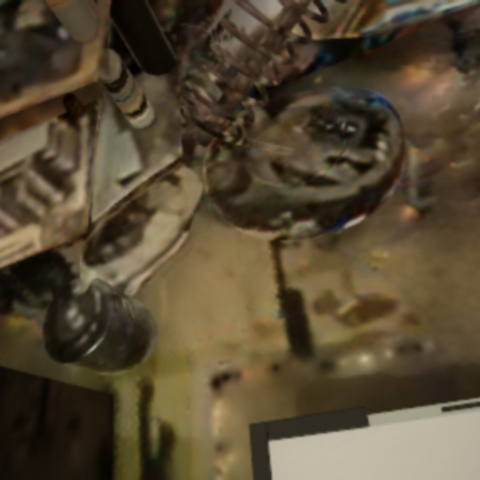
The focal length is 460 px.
### Width across the dark grey cylinder, please. I need it in cm. Roughly is fine.
6 cm.

### From the dark grey cylinder located at (x=112, y=325), how far is the dark round scrap located at (x=359, y=149)? I need it in cm. Roughly is fine.
15 cm.

### open gripper how much for the beige oval container? I need it in cm. Roughly is fine.
4 cm.

### What's the overall length of the beige oval container? I need it in cm. Roughly is fine.
7 cm.

